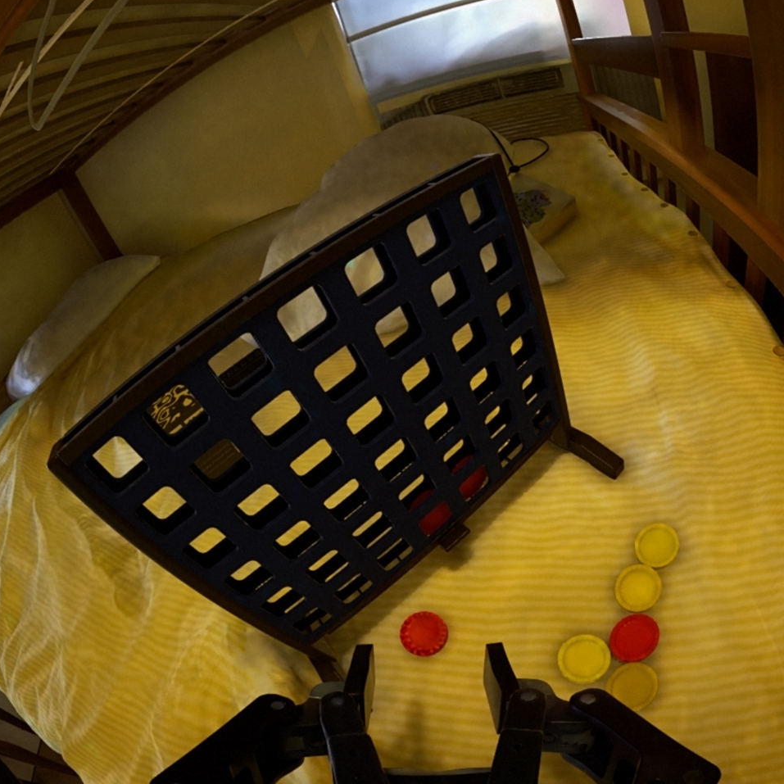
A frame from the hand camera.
| TCP correction for point (x=445, y=505) | right: 1.3 centimeters, then up: 4.7 centimeters |
| the yellow chip @ (x=635, y=586) from gripper fingertips | 15.5 centimeters |
| camera range to the red chip @ (x=426, y=640) | 23.9 centimeters |
| distance, fingertips to point (x=224, y=516) | 11.3 centimeters |
| point (x=641, y=403) side-to-side offset from the gripper axis | right: 18.7 centimeters |
